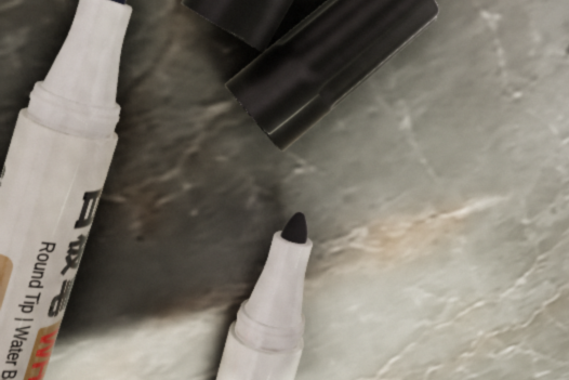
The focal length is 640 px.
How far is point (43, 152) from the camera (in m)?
0.088
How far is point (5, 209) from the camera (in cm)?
9.0
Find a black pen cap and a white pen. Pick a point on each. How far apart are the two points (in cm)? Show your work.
Black pen cap: at (312, 73), depth: about 9.7 cm
White pen: at (272, 331), depth: about 10.9 cm
Difference across the image: about 4.3 cm
Depth difference = 10.9 - 9.7 = 1.2 cm
Distance = sqrt(difference across the image^2 + depth difference^2) = sqrt(4.3^2 + 1.2^2) = 4.5 cm
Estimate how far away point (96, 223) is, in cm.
10.6
